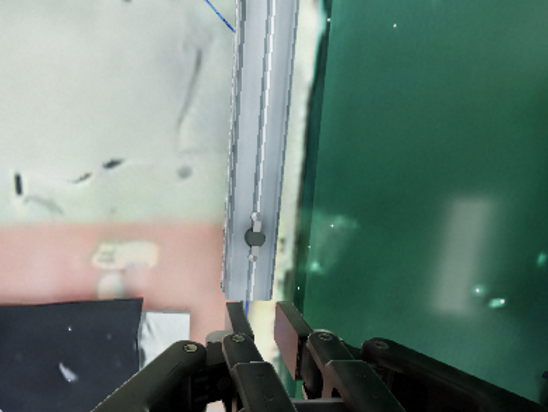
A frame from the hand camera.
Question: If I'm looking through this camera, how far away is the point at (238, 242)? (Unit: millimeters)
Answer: 190 millimetres

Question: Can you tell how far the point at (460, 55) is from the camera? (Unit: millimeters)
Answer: 266 millimetres

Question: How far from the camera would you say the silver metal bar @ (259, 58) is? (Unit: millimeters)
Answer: 187 millimetres

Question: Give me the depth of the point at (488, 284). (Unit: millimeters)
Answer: 289 millimetres

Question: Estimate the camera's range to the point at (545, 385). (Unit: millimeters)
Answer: 313 millimetres

